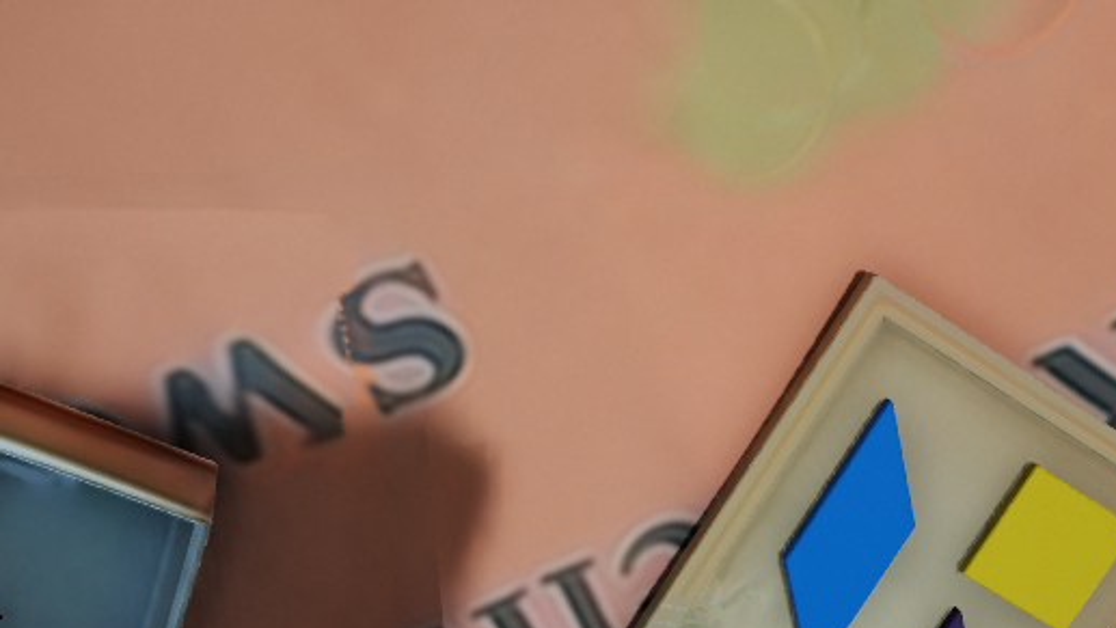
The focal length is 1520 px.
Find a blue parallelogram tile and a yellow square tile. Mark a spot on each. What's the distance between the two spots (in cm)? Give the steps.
Blue parallelogram tile: pixel (832, 531), depth ≈ 34.0 cm
Yellow square tile: pixel (1041, 540), depth ≈ 34.8 cm
Offset across the image ≈ 4.9 cm
Depth offset = 34.8 − 34.0 = 0.8 cm
Total distance = √(offset across the image² + depth offset²) = √(4.9² + 0.8²) = 5.0 cm
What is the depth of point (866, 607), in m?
0.35
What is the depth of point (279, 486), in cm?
32.7
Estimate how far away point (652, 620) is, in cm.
34.0
